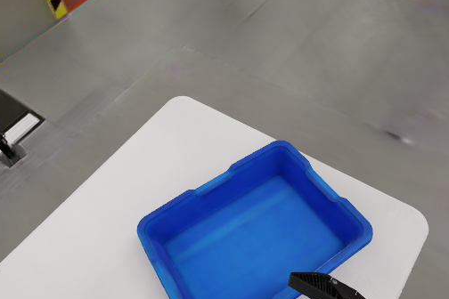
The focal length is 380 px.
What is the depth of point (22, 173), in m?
1.85
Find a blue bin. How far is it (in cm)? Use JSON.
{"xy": [205, 233], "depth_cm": 69.8}
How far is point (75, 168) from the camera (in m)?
1.82
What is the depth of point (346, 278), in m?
0.62
